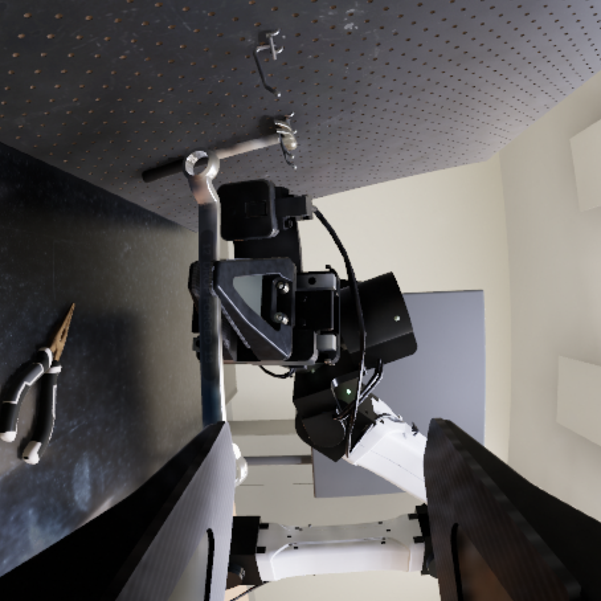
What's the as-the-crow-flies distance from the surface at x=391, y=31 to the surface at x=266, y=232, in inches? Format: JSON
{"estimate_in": 7.2}
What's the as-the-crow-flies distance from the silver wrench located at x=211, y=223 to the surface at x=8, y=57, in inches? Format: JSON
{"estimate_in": 6.5}
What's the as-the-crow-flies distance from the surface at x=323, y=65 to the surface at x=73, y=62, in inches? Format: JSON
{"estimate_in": 7.7}
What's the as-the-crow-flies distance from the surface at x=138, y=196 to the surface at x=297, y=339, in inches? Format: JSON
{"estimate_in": 14.5}
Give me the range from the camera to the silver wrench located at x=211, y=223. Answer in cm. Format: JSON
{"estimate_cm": 23.1}
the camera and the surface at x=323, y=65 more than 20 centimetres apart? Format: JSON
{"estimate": true}
